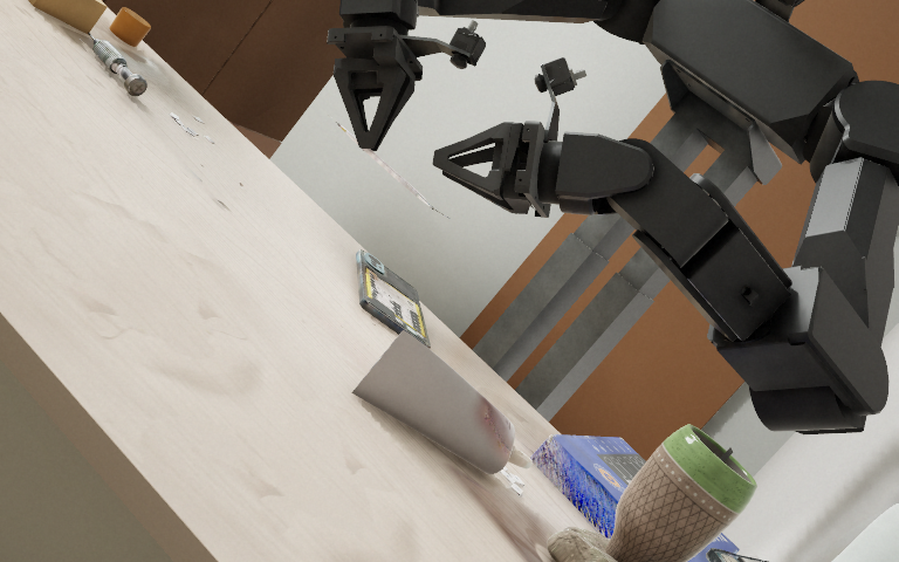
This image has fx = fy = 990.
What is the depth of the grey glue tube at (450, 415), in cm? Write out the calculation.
Actual span ~ 4.6 cm
Edge pixels: (432, 440), (473, 387)
Span in the image = sqrt((473 - 432)**2 + (440 - 387)**2) = 67 px
Depth = focal length * actual span / span in the image = 990 * 4.6 / 67 = 68.0 cm
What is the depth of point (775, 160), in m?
1.374
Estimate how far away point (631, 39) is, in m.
1.377
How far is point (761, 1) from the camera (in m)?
1.254
